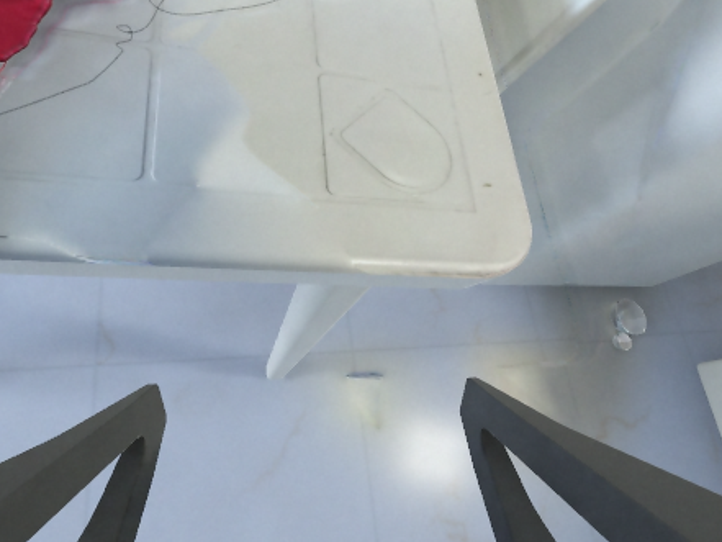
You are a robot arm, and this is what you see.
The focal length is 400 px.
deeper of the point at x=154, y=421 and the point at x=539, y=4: the point at x=539, y=4
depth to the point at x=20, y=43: 21 cm
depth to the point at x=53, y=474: 6 cm
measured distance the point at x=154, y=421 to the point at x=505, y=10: 74 cm
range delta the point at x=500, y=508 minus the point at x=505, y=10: -56 cm
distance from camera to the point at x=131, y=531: 9 cm
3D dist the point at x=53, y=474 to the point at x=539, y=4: 71 cm
